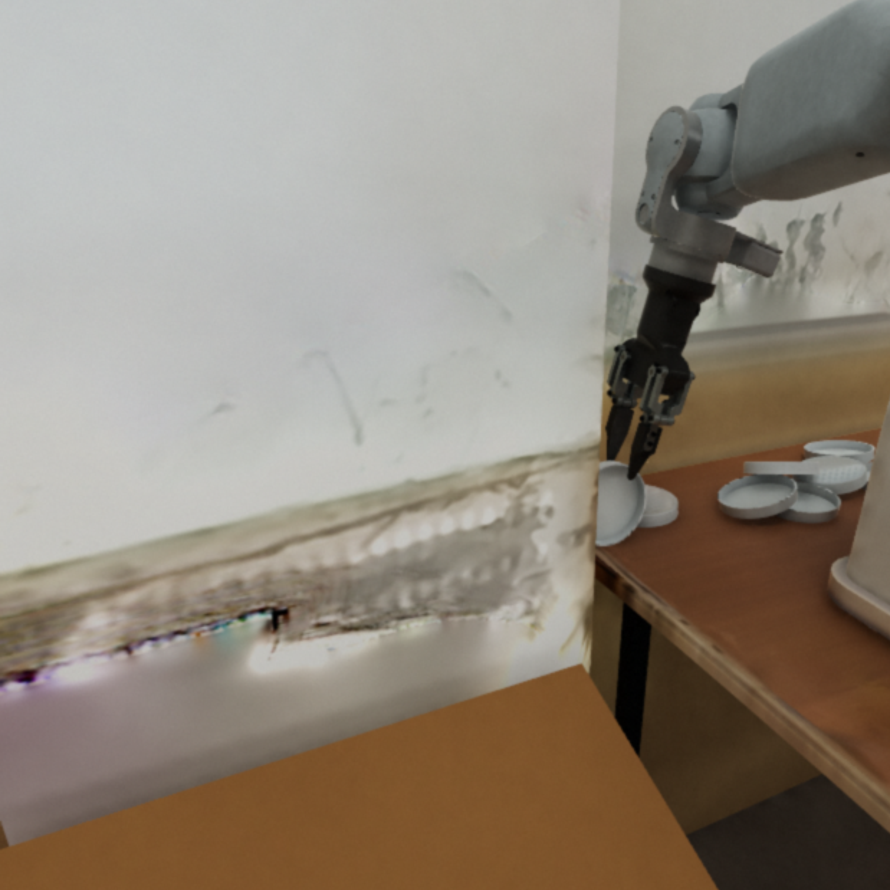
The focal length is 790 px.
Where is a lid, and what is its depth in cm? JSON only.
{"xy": [769, 493], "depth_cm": 91.2}
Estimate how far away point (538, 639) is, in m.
0.759
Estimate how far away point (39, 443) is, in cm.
50.6
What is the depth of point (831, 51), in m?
0.515
